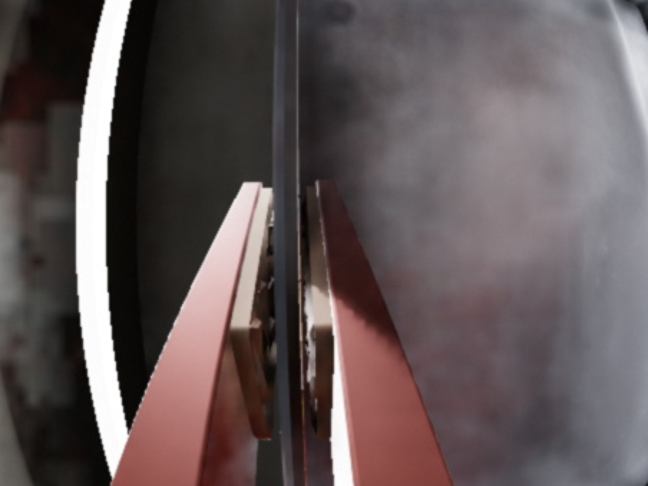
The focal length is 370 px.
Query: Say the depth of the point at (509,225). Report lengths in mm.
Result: 90 mm
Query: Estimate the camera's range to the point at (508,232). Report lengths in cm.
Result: 9.0 cm
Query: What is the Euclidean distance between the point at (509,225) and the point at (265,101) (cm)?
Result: 32.4 cm
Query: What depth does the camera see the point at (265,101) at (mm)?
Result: 358 mm
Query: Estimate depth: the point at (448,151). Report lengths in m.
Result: 0.089 m
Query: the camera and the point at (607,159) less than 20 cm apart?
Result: yep
